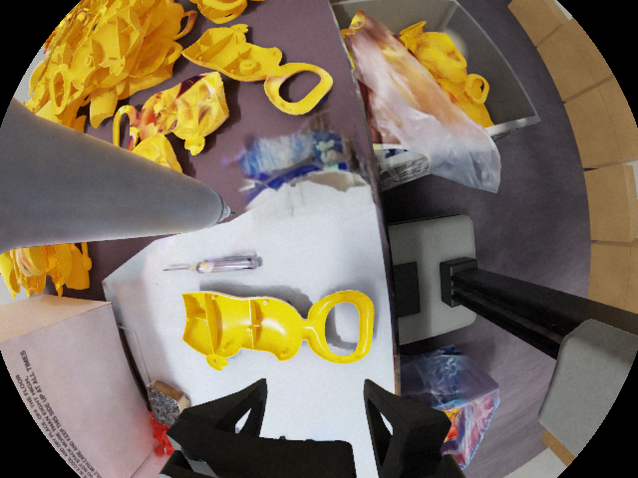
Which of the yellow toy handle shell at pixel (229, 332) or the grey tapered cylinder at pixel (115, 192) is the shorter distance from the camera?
The closer one is the grey tapered cylinder.
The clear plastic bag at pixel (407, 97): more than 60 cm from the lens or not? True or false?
false
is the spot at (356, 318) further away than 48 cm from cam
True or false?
false
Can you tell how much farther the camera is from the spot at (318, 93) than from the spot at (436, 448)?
The spot at (318, 93) sits 17.7 cm further back.
